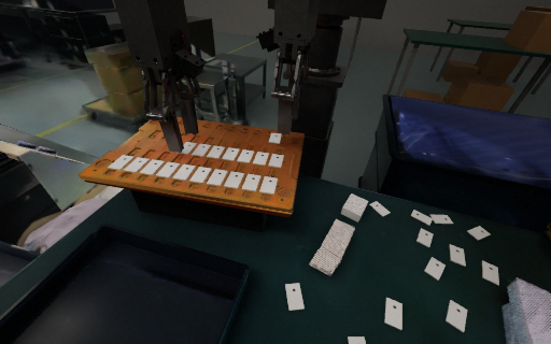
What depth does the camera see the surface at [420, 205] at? About 483 millimeters.
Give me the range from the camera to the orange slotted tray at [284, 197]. About 334 millimeters.
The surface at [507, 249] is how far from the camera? About 410 millimeters.
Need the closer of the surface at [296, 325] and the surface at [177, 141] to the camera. The surface at [296, 325].
